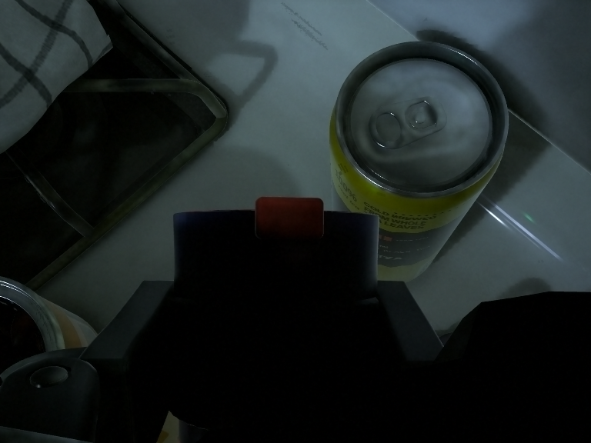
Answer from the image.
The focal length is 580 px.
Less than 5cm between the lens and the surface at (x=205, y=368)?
no
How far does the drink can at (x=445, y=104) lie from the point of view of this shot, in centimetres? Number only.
18.3
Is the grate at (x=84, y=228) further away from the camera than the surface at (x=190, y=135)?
no
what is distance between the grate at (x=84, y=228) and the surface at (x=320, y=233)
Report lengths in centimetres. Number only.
25.2
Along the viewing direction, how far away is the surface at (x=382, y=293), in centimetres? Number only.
10.5
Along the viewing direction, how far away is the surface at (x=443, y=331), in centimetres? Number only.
30.3
